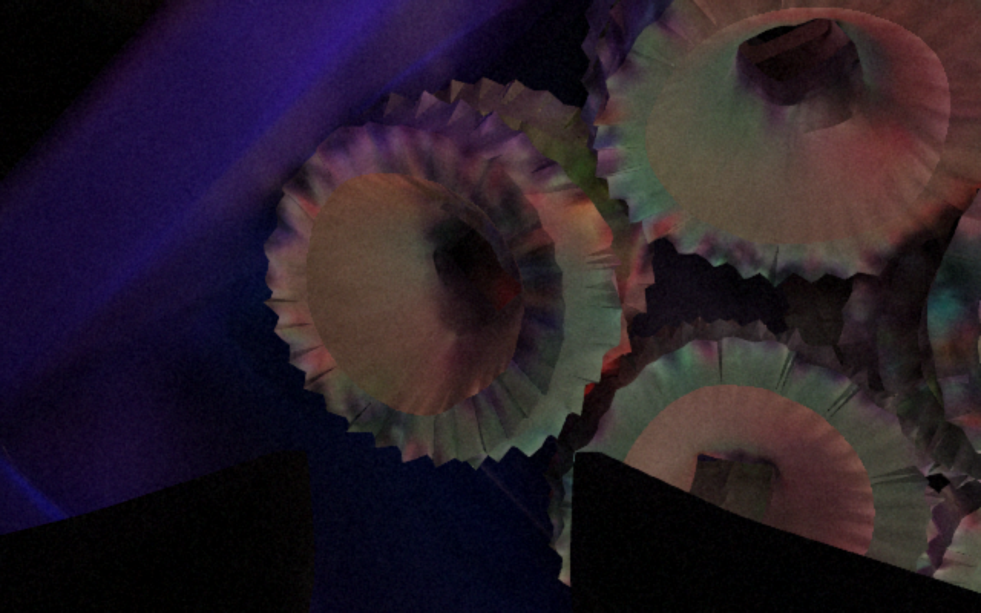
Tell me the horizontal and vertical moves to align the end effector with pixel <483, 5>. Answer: Right by 0.4 centimeters, up by 4.6 centimeters.
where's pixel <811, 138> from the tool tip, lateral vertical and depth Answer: Right by 6.0 centimeters, up by 2.4 centimeters, forward by 7.8 centimeters.
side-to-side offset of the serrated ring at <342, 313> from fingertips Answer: Left by 2.2 centimeters.
